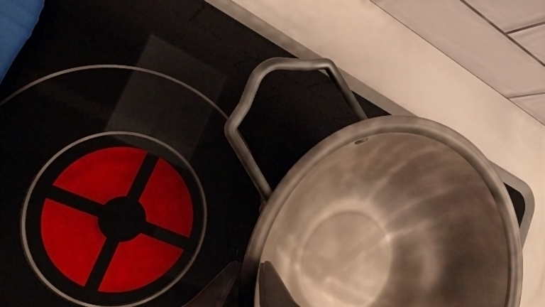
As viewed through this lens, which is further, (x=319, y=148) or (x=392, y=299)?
(x=392, y=299)

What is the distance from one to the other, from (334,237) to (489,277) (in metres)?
0.054

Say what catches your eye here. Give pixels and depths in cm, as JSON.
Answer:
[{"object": "silver metal pan", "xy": [429, 247], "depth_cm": 16.6}]

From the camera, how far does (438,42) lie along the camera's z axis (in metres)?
0.220

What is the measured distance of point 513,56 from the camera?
20.7 cm

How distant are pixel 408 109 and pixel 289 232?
10.3 cm

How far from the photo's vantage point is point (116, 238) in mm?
160

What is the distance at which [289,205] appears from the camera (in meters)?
0.142

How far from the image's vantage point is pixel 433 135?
0.135 meters

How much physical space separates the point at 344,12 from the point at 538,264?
0.176 metres

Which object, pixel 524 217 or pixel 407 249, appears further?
pixel 524 217

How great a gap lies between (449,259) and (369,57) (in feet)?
0.310

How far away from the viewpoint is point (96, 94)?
0.158 metres

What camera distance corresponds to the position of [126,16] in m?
0.162

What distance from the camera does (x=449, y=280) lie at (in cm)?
16.3

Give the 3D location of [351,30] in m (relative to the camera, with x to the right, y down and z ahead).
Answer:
(0.035, -0.054, 0.205)

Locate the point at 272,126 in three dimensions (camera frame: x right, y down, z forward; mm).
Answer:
(0, -11, 185)

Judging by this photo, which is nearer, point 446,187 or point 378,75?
point 446,187
